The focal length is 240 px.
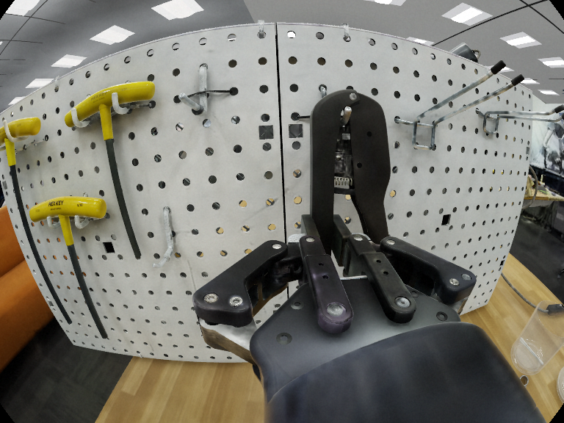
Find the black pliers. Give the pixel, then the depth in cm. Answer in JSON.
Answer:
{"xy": [348, 145], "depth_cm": 15.2}

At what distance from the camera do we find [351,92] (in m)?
0.139

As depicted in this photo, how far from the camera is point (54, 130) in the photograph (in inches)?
6.33

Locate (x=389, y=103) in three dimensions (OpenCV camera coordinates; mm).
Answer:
(102, -103, 191)

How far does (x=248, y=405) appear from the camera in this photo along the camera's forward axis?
229 millimetres

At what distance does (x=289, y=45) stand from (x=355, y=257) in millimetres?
175

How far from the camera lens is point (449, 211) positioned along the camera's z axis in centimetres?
24.0

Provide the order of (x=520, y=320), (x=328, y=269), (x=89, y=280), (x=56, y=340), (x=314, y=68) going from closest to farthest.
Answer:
(x=328, y=269)
(x=314, y=68)
(x=89, y=280)
(x=520, y=320)
(x=56, y=340)

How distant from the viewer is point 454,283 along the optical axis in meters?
0.082

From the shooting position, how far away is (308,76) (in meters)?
0.177

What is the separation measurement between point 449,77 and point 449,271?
22.3 centimetres

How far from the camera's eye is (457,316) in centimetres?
6.8

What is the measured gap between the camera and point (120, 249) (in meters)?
0.218

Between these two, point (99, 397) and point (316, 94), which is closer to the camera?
point (316, 94)

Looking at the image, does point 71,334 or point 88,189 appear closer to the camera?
point 88,189

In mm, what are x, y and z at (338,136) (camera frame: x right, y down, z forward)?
(38, -51, 150)

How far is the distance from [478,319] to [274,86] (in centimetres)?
50.0

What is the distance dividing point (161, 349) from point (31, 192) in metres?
0.287
